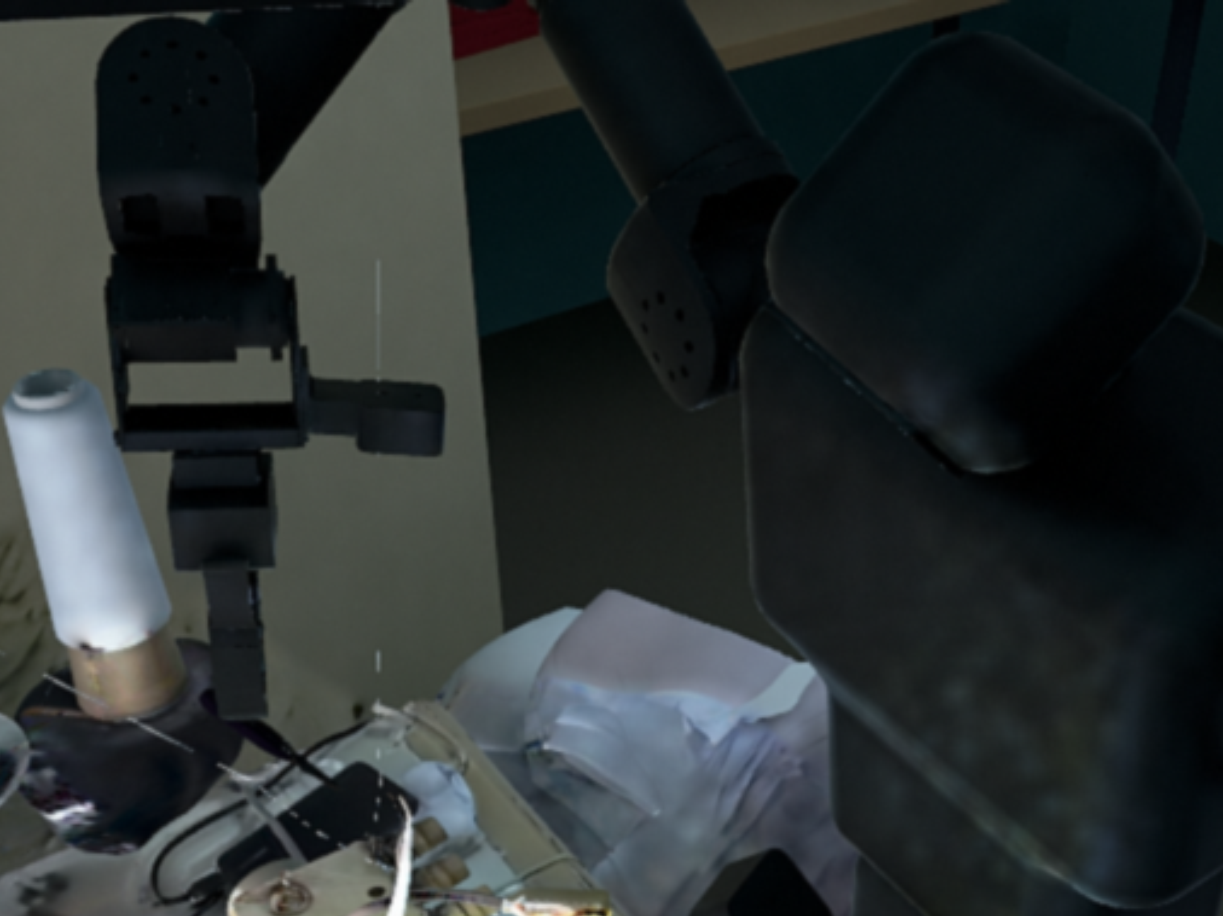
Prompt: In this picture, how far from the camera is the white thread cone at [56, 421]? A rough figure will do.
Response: around 38 inches

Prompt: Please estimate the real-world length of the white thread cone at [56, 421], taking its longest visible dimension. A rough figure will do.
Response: around 7 inches

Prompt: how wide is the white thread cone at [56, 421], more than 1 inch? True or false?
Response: true

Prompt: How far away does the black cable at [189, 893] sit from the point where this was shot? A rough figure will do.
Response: around 45 inches

